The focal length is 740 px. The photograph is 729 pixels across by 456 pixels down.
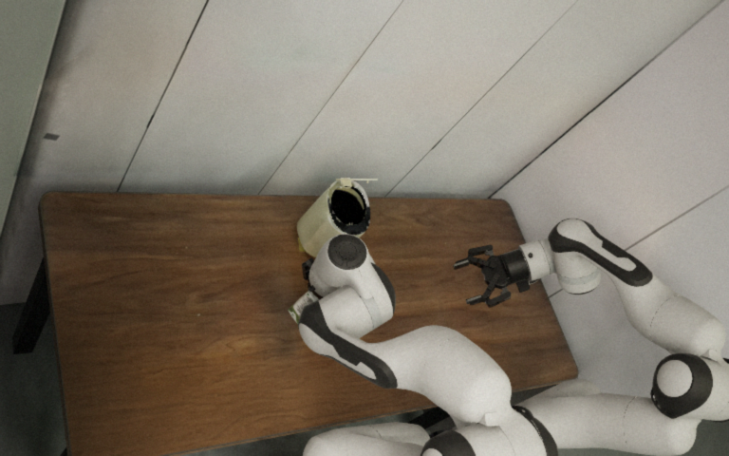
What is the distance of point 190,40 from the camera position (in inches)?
54.79

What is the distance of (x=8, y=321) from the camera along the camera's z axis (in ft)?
6.957

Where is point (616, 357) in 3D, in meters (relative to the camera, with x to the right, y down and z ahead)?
(0.684, 0.351, 2.001)

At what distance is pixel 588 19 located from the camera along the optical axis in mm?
1687

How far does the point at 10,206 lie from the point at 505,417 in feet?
4.070

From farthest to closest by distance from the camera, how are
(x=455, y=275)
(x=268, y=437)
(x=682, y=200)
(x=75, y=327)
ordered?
(x=455, y=275), (x=682, y=200), (x=268, y=437), (x=75, y=327)

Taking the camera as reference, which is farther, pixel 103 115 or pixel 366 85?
pixel 366 85

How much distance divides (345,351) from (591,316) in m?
1.084

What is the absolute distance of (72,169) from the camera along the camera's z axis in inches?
64.74

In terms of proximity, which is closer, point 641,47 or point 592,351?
point 641,47

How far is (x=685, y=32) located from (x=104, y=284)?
4.887 ft

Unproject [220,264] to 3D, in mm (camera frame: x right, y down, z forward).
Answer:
(-328, 83, 1681)

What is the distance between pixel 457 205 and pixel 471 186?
0.457 ft

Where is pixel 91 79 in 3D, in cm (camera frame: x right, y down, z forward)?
(-51.8, -28.2, 140.0)

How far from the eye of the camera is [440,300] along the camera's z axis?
196.6 centimetres

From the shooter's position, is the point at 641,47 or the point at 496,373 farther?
the point at 641,47

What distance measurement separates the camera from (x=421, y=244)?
2034mm

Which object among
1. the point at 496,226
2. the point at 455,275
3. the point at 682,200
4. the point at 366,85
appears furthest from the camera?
the point at 496,226

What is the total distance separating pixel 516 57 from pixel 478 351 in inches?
35.52

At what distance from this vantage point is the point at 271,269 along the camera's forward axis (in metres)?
1.743

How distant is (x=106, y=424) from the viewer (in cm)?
138.5

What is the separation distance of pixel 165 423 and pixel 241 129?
67.9 cm

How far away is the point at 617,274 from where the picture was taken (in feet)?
4.937
